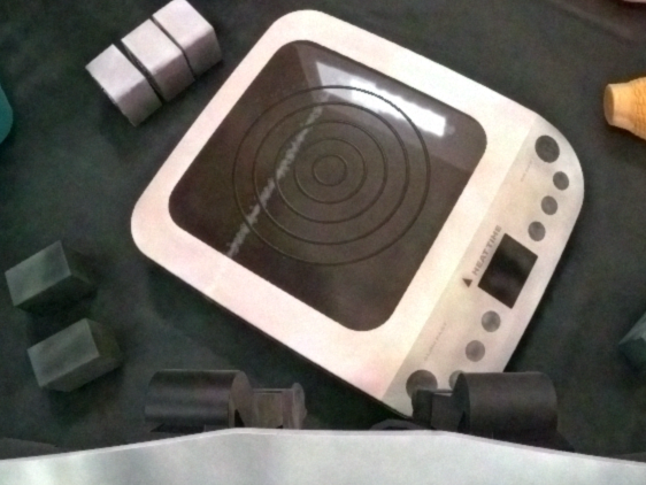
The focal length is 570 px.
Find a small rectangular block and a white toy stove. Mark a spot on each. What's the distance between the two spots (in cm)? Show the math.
Small rectangular block: pixel (79, 349), depth ≈ 23.6 cm
White toy stove: pixel (291, 235), depth ≈ 24.6 cm
Gap in the image plane ≈ 11.1 cm
Depth gap = 24.6 − 23.6 = 1.0 cm
Straight-line distance = √(gap in the image plane² + depth gap²) = √(11.1² + 1.0²) = 11.1 cm
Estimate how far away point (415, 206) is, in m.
0.25
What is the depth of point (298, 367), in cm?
26.2
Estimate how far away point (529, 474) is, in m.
0.07
